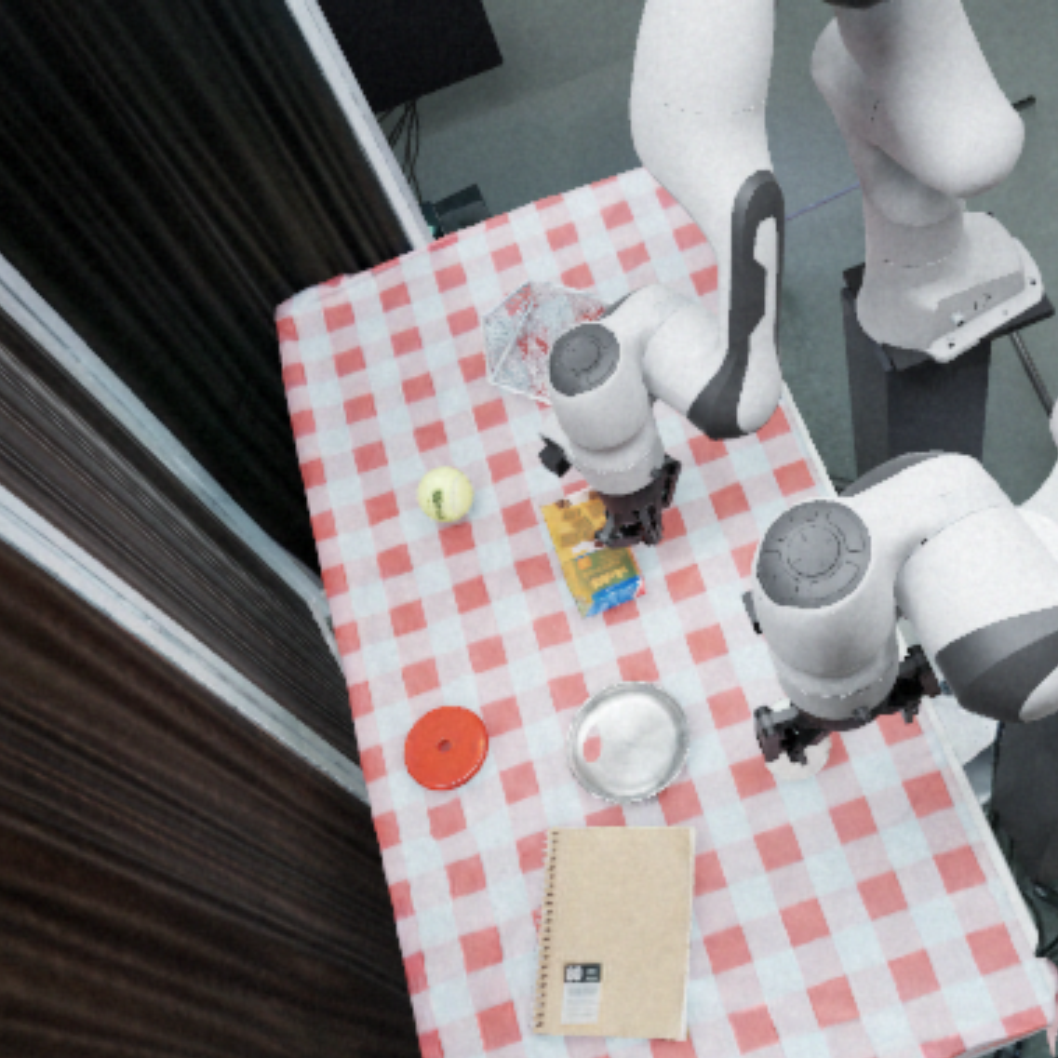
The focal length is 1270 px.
To grasp the yellow tennis ball seen at (453, 492), the gripper must open about 0.2 feet.
A grasp on the red round disc seen at (431, 769) requires a jaw opening of about 0.3 feet.
Edge to edge, the brown spiral notebook seen at (637, 905) spans about 0.5 feet.
The real width of the silver metal plate seen at (626, 729) is roughly 0.4 feet.
In terms of distance to the camera, between the brown spiral notebook seen at (637, 905) and the yellow tennis ball seen at (453, 492) the larger belongs to the yellow tennis ball.
